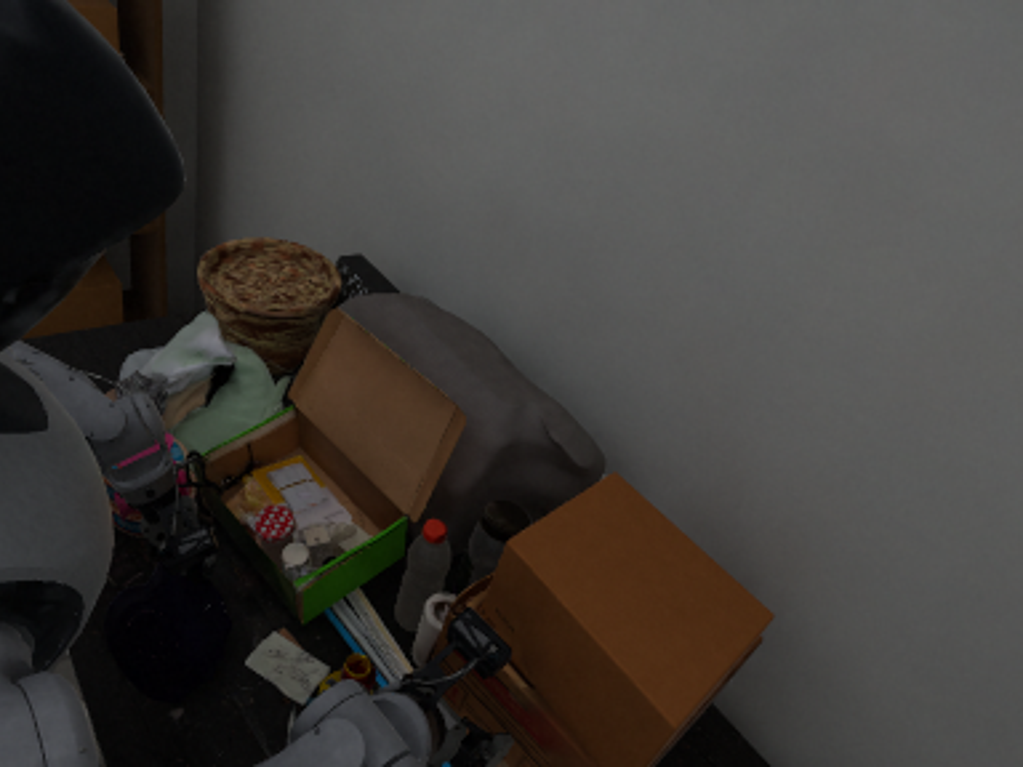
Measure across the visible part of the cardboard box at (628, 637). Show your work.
True span ≈ 26.0 cm
Endpoints: (516, 535), (702, 704)
Span in the image = √((702 − 516)² + (704 − 535)²) = 251 px
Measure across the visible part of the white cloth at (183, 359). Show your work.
True span ≈ 14.1 cm
Endpoints: (154, 379), (220, 335)
Span in the image = √((220 − 154)² + (379 − 335)²) = 79 px
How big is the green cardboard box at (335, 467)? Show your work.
True span ≈ 38.4 cm
Endpoints: (253, 561), (420, 372)
Span in the image = √((420 − 253)² + (561 − 372)²) = 252 px
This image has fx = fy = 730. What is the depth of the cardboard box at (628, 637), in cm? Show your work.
Distance = focal length × true span ÷ span in the image = 730 × 26.0 ÷ 251 = 75.6 cm
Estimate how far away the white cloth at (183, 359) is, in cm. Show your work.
Distance = focal length × true span ÷ span in the image = 730 × 14.1 ÷ 79 = 130.3 cm
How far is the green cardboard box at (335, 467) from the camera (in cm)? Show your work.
Distance = focal length × true span ÷ span in the image = 730 × 38.4 ÷ 252 = 111.2 cm
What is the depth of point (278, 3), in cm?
184.7
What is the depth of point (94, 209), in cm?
41.7
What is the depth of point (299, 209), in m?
1.995
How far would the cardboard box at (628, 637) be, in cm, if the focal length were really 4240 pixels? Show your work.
Distance = focal length × true span ÷ span in the image = 4240 × 26.0 ÷ 251 = 439.2 cm
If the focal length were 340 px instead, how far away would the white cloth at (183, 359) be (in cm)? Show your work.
Distance = focal length × true span ÷ span in the image = 340 × 14.1 ÷ 79 = 60.7 cm
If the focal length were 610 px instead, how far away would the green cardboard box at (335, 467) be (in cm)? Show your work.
Distance = focal length × true span ÷ span in the image = 610 × 38.4 ÷ 252 = 93.0 cm
